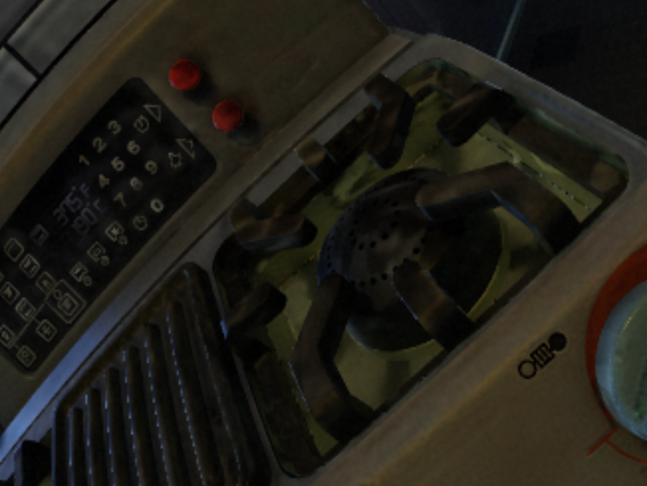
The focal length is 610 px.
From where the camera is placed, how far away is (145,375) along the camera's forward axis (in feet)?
0.74

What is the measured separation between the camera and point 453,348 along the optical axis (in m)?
0.14

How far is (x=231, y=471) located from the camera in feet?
0.54

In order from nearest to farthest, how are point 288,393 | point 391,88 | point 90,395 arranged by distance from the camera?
point 288,393, point 391,88, point 90,395

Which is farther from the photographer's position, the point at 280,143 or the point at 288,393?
the point at 280,143

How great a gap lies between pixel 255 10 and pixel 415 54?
8.0cm

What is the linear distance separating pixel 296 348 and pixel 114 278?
161 millimetres

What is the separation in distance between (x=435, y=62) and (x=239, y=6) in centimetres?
9.8

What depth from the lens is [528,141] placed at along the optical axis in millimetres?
175

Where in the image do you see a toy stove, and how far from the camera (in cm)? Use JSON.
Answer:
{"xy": [247, 344], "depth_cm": 19.3}

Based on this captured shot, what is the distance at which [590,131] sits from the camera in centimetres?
15.4

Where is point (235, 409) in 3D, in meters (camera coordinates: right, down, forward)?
(-0.027, 0.048, 0.171)

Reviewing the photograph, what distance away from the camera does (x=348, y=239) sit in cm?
19.7

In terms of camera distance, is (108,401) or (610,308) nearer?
(610,308)

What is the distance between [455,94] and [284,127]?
0.09 m

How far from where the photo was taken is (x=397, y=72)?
242mm

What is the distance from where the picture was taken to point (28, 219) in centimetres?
28.2

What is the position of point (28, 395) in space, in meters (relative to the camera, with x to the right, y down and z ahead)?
(-0.167, 0.081, 0.304)
